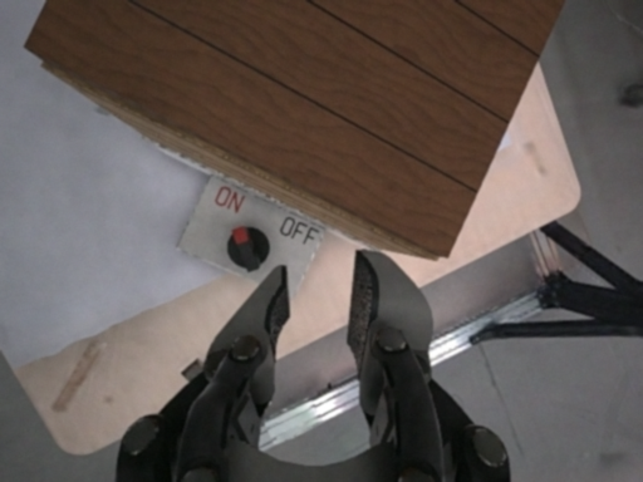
[request] How far do the fingertips need to slide left or right to match up with the wooden tray @ (215,152) in cm?
[reply] left by 4.5 centimetres
[request] What is the Euclidean distance from the gripper fingertips to pixel (529,84) in cm?
[reply] about 34.1 centimetres
[request] how far in front of the tool tip is the wooden tray @ (215,152), along the approach
[cm]
[reply] about 1.9 centimetres
[request] I need to line up with pixel (38,315). How far sideways in cm?
[reply] left by 23.2 centimetres
